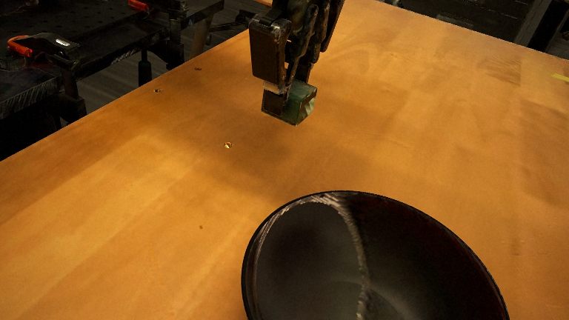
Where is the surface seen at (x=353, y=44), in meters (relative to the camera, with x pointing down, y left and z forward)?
(-0.201, -0.121, 0.747)

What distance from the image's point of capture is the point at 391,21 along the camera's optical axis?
880 millimetres

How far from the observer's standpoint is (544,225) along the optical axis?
447 millimetres

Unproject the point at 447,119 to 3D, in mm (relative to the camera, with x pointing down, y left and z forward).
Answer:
(-56, -226, 592)

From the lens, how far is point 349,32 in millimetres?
788

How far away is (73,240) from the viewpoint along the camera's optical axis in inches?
13.26

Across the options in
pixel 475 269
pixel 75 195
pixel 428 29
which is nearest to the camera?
pixel 475 269

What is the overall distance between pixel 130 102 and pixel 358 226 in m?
0.307

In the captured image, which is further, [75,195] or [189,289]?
[75,195]

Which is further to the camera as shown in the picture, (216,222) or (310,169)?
(310,169)

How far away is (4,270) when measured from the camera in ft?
1.007

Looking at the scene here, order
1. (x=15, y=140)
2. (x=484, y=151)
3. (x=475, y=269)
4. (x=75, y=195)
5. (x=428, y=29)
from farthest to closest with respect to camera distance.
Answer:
(x=428, y=29)
(x=15, y=140)
(x=484, y=151)
(x=75, y=195)
(x=475, y=269)

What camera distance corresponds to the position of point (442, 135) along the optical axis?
1.822 ft

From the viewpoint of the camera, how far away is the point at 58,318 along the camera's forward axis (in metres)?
0.286

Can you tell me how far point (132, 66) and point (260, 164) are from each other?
177.4cm

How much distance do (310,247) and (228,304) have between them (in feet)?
0.252

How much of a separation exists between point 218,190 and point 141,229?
0.082m

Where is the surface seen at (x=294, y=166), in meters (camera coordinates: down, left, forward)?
(0.007, -0.011, 0.455)

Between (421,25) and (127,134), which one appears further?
(421,25)

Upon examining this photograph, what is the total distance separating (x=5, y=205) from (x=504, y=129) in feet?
1.950

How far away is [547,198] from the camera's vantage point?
0.485m

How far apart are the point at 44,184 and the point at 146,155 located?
0.094m

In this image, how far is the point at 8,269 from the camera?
308mm
